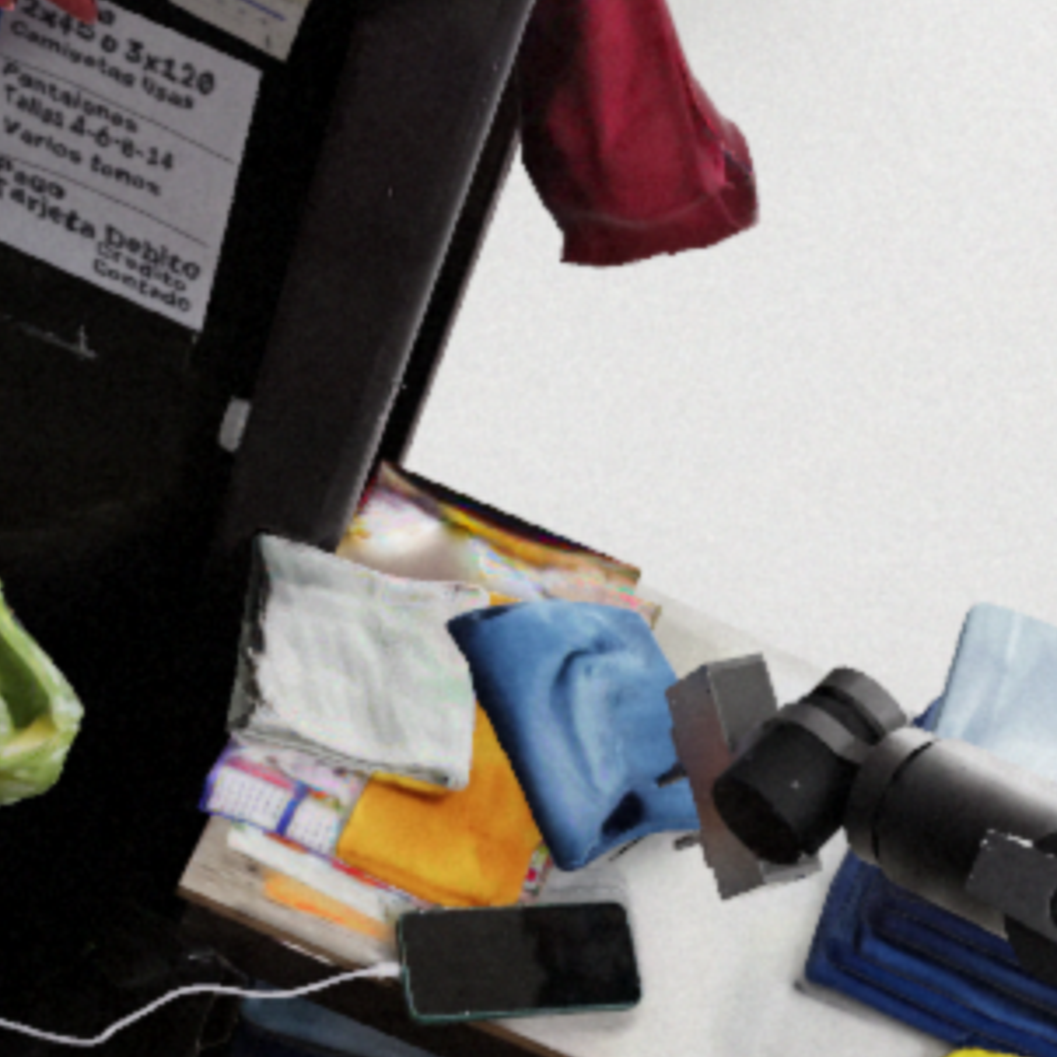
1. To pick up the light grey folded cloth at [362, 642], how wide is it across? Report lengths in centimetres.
Approximately 16cm
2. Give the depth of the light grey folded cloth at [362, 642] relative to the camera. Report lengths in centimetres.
Approximately 159cm
